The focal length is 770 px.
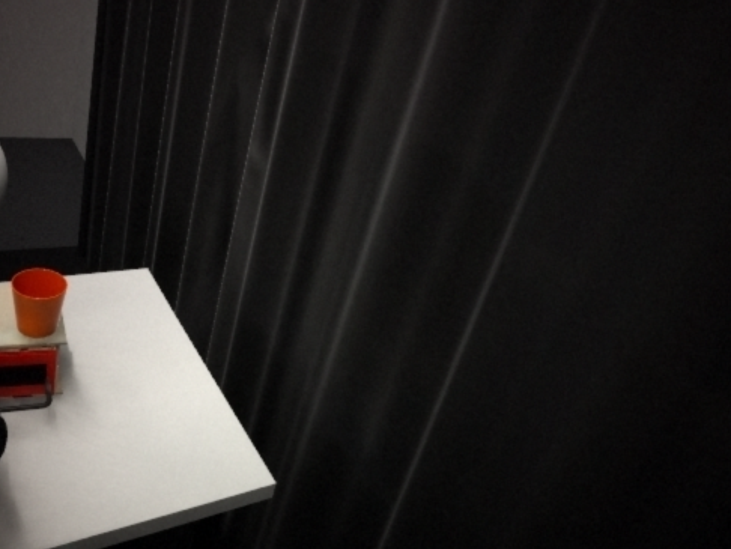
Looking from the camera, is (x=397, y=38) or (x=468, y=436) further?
(x=397, y=38)

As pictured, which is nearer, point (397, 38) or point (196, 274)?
point (397, 38)

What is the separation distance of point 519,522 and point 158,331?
2.453 ft

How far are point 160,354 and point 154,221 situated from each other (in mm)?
847

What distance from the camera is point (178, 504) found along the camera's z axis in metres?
1.124

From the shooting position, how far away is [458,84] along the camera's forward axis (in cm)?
106.7

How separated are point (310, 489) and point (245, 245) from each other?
0.530 meters

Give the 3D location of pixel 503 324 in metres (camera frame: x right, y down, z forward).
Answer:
(0.182, 0.066, 1.024)

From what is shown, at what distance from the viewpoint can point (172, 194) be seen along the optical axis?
200.1 centimetres

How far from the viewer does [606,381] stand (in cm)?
88.6

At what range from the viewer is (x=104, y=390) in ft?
4.179

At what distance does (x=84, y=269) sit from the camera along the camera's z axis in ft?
9.082

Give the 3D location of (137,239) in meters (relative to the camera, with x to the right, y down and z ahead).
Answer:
(-0.684, -0.104, 2.317)

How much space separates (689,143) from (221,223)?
120.4 cm

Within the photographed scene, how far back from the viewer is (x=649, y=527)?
35.17 inches

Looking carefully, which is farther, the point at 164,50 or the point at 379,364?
the point at 164,50

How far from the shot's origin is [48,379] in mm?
1188
